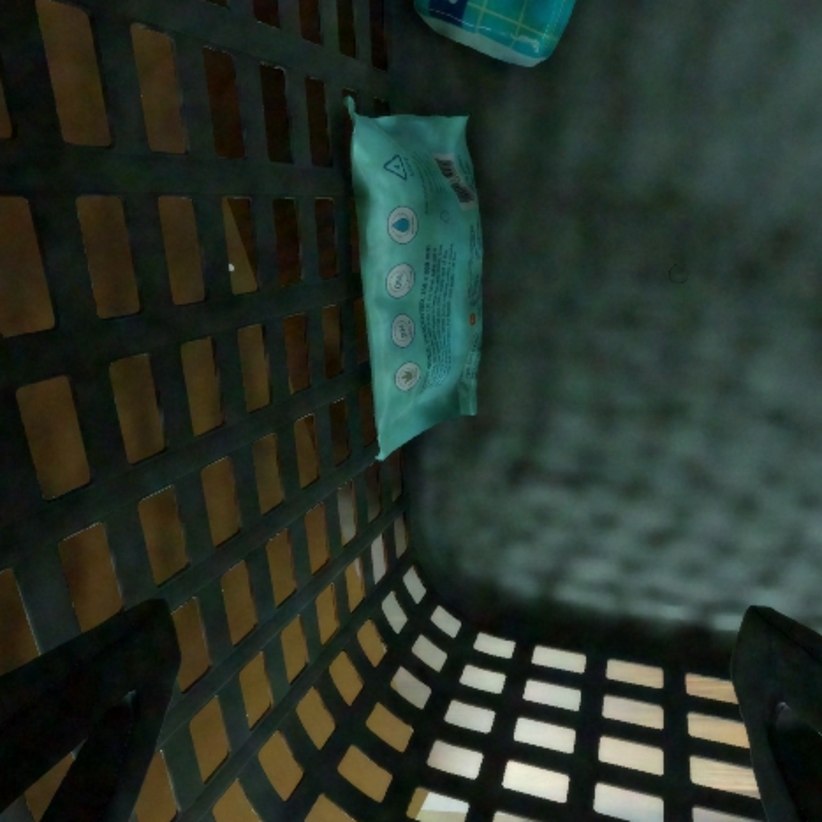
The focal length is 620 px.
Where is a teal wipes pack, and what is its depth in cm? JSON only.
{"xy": [398, 169], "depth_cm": 21.0}
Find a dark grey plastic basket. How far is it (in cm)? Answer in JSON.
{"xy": [747, 389], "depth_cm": 25.6}
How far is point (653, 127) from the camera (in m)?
0.235
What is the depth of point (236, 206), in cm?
33.2
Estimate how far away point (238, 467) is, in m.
0.191
